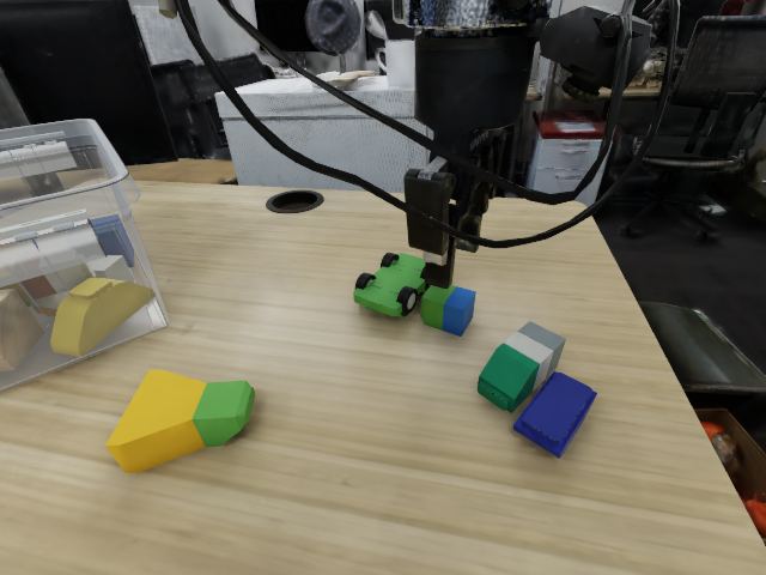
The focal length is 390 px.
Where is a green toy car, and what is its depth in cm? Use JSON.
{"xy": [395, 271], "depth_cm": 42.0}
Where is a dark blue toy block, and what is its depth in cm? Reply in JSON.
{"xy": [541, 427], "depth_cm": 25.6}
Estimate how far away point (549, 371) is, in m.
0.32
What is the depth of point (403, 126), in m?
0.15
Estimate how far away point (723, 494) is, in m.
0.24
